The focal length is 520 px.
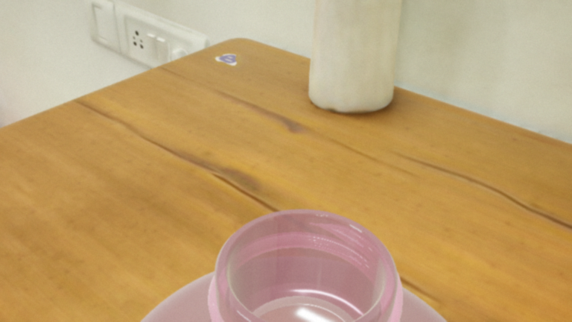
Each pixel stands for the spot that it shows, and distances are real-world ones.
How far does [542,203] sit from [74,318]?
0.33 metres

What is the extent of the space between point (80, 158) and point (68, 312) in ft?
0.54

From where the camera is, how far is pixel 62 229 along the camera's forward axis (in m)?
0.36

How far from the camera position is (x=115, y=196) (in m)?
0.39

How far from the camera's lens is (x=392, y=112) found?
50.1 cm

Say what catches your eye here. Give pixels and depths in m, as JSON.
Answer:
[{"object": "white cylinder", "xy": [358, 37], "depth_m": 0.458}]

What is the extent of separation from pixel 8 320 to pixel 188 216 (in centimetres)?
12.7

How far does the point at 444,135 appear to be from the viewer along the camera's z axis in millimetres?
468

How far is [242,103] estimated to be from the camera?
512 millimetres

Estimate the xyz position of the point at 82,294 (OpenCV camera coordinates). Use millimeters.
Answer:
(-121, 80, 311)

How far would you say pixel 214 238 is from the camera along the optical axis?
0.35 metres

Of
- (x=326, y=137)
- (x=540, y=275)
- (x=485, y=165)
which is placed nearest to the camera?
(x=540, y=275)

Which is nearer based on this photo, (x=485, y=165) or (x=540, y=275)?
(x=540, y=275)

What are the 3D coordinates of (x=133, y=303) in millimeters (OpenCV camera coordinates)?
(-89, 84, 306)

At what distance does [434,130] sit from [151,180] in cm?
25.3

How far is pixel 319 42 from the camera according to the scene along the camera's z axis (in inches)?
18.79

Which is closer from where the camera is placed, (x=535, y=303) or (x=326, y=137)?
(x=535, y=303)

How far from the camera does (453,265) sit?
0.34 m
